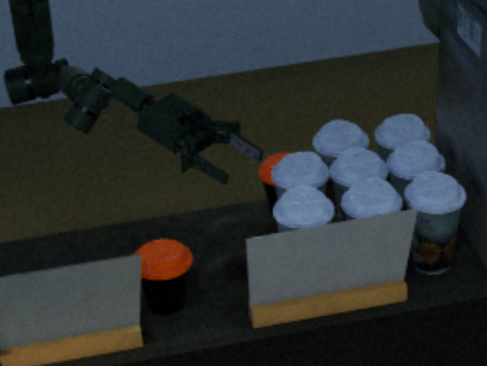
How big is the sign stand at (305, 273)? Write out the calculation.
Physical size ≈ 24.8 cm
Opposite edges: (248, 283), (409, 255)
Apparent size = √((409 − 248)² + (283 − 255)²) = 163 px
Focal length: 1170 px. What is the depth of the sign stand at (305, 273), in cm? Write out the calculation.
Depth = focal length × physical size / apparent size = 1170 × 24.8 / 163 = 178.0 cm
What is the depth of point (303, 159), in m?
1.878
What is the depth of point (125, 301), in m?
1.711
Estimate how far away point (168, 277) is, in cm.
174.4
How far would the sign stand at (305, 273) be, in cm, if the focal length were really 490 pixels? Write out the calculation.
Depth = focal length × physical size / apparent size = 490 × 24.8 / 163 = 74.6 cm
